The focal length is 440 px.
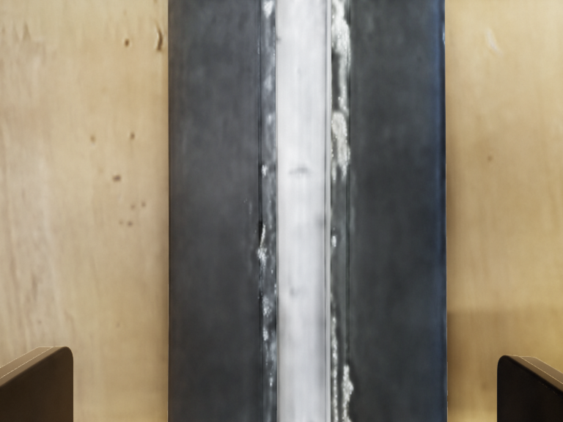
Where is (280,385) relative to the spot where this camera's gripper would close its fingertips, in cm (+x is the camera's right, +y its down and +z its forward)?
(0.0, 0.6, 1.7)

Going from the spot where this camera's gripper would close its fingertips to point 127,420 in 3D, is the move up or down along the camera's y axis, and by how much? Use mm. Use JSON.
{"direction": "down", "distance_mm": 19}

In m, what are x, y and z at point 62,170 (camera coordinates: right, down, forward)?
(-0.062, -0.012, 0.126)

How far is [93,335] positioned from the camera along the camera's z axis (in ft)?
0.411

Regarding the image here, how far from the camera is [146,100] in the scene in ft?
0.411

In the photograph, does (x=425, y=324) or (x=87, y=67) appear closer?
(x=425, y=324)

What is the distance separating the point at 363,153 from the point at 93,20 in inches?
3.38

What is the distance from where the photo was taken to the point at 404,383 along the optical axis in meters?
0.104

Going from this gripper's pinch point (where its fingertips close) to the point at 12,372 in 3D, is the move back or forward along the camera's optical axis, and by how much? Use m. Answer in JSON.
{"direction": "back", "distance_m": 0.028}

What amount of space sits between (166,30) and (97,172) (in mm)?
45

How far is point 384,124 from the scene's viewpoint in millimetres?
105

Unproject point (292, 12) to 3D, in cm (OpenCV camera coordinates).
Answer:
(0.3, -5.4, 11.9)

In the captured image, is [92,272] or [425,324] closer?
[425,324]

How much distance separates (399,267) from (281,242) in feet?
0.105

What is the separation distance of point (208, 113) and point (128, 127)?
0.031 metres

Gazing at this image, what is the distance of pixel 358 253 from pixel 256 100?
0.145 ft

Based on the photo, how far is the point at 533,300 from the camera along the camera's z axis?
0.403ft

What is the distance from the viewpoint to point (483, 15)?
0.406ft

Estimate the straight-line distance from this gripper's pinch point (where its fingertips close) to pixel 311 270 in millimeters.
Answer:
31

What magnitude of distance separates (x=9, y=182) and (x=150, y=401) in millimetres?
74

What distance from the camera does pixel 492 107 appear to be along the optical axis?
0.405 feet

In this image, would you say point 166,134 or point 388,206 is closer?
point 388,206

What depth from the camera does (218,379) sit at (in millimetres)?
107

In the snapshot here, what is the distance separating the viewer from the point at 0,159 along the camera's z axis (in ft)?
0.413

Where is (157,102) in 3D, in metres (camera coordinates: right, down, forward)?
(-0.035, -0.031, 0.125)
